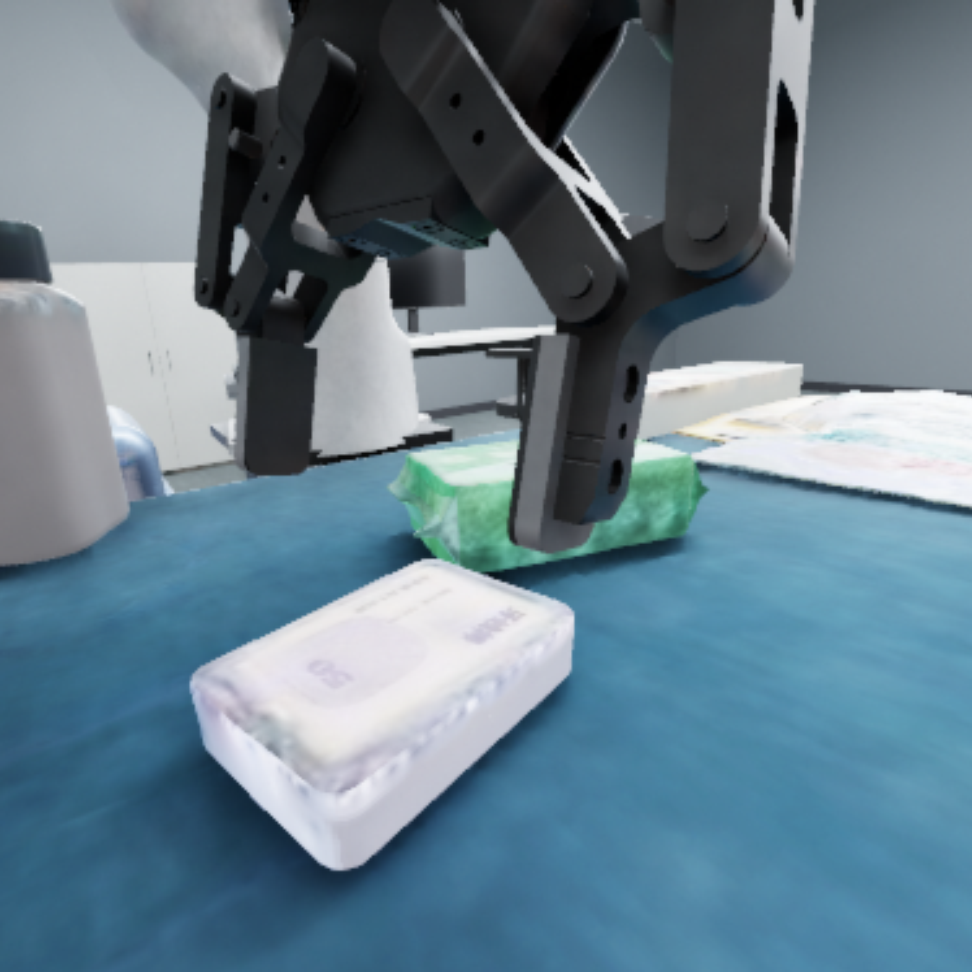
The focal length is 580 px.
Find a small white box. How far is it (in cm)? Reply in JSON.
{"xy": [406, 703], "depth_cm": 12.8}
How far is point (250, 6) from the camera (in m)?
0.369
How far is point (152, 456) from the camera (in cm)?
50.6
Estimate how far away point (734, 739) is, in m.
0.142
